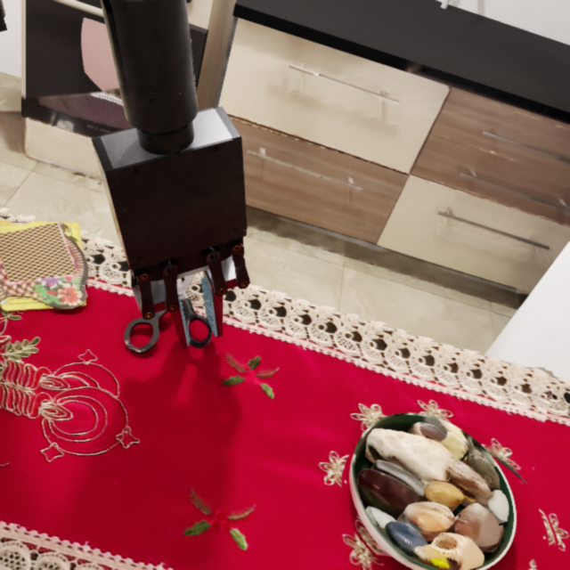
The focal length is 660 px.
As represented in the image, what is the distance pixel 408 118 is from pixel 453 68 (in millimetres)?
203

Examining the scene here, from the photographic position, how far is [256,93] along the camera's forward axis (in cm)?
210.9

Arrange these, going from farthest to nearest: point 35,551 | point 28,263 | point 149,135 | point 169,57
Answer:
1. point 28,263
2. point 35,551
3. point 149,135
4. point 169,57

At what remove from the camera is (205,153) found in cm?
43.7

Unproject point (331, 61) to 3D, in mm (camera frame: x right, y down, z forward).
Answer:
(142, -681, 2009)

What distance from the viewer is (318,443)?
57.4cm

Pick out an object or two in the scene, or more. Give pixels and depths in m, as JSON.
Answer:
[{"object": "flowered basket-shaped card", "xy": [44, 248], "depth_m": 0.643}, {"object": "white bowl", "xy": [401, 423], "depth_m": 0.595}]

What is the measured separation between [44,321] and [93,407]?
0.329 feet

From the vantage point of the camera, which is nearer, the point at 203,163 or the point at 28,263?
the point at 203,163

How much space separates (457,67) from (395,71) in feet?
0.620

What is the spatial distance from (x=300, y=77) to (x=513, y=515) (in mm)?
1733

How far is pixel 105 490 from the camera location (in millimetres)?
494

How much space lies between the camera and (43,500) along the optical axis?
18.72 inches

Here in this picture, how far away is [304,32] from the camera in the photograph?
6.342 ft

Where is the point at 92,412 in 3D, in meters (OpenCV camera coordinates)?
(-0.156, 0.104, 0.536)

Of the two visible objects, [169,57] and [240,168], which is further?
[240,168]

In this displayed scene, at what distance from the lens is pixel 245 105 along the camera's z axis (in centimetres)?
214.3

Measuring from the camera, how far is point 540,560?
551 millimetres
